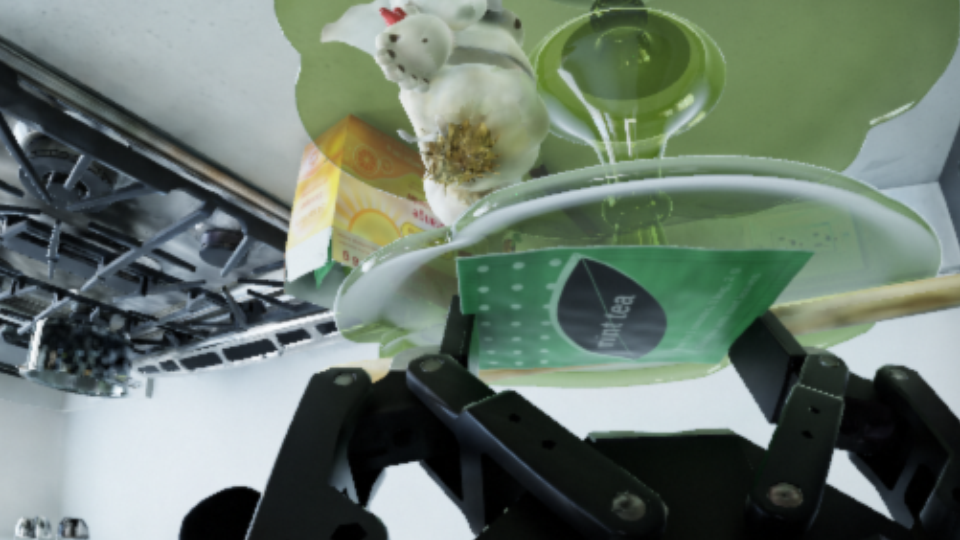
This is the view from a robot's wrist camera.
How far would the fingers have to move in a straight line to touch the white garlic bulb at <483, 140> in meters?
0.069

